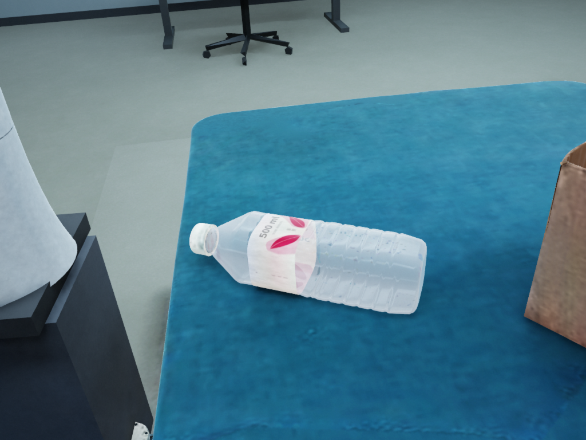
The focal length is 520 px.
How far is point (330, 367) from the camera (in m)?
0.41
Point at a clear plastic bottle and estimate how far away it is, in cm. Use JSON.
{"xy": [336, 268], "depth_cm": 43.6}
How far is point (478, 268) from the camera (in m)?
0.50
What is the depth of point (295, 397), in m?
0.39
